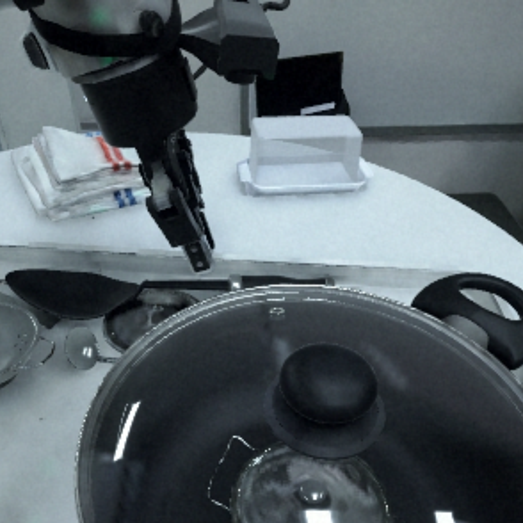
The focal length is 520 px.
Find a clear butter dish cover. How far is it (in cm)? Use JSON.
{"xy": [273, 152], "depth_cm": 65.5}
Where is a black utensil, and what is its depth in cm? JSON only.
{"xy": [73, 289], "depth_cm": 52.2}
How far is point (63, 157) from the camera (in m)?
0.658
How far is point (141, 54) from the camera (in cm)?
32.1
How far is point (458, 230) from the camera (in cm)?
62.8
